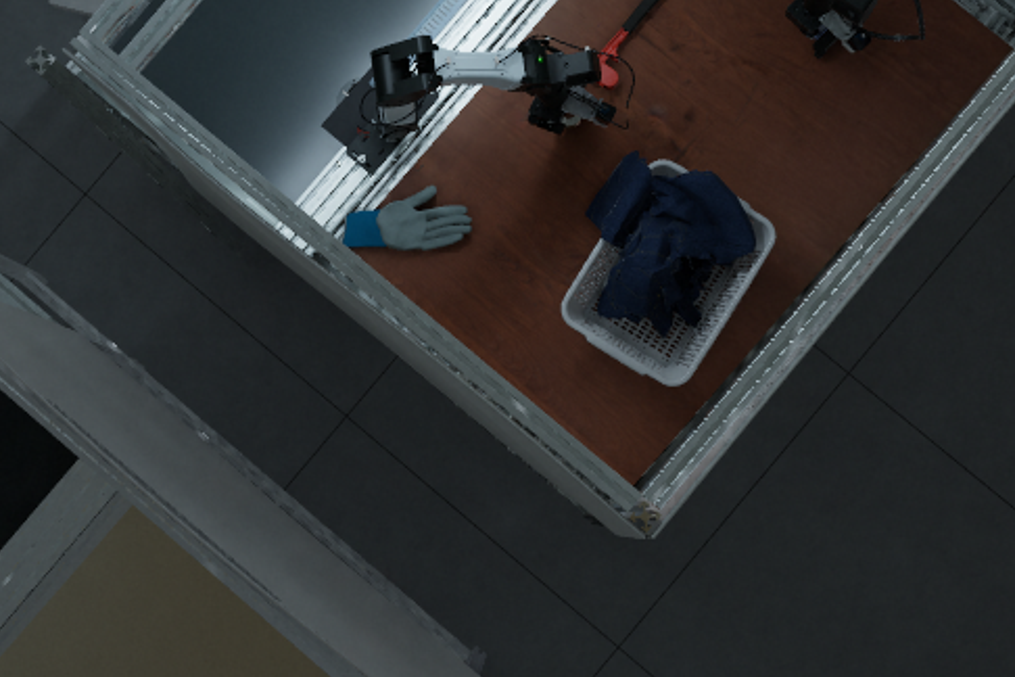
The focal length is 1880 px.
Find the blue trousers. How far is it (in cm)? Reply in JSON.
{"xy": [648, 222], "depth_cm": 334.8}
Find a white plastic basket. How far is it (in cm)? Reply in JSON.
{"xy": [571, 312], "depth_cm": 338.6}
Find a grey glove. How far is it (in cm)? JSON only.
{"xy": [358, 230], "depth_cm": 349.9}
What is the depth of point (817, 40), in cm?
345.8
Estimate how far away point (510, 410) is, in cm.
246.4
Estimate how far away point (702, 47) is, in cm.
349.5
